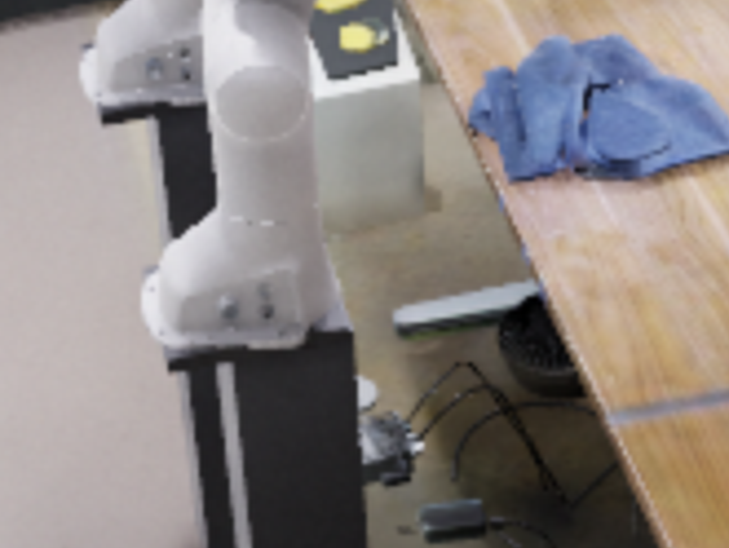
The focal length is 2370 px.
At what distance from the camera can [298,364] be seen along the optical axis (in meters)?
2.663

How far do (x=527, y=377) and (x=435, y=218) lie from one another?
51.0cm

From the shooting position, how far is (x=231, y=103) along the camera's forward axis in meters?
2.378

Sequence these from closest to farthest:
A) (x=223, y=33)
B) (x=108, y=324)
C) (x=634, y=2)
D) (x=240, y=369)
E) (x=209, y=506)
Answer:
(x=223, y=33), (x=240, y=369), (x=634, y=2), (x=209, y=506), (x=108, y=324)

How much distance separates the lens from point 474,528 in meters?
3.162

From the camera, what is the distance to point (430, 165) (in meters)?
4.373

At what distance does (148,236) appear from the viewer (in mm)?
4244

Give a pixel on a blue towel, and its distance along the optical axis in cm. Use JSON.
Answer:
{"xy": [554, 86], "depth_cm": 289.0}

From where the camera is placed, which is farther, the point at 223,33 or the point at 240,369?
the point at 240,369

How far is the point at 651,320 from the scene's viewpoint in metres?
2.643

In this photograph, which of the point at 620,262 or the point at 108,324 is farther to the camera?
the point at 108,324

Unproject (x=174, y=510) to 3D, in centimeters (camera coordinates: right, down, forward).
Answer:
(-29.4, 36.7, 368.8)

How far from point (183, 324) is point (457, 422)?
126.7 cm

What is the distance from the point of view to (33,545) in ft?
11.934

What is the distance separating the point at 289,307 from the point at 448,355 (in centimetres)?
136.0

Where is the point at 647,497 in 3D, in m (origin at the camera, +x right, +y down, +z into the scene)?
(0.280, 0.222, 2.428)

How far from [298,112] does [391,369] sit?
5.149ft

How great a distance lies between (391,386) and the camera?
3.896 metres
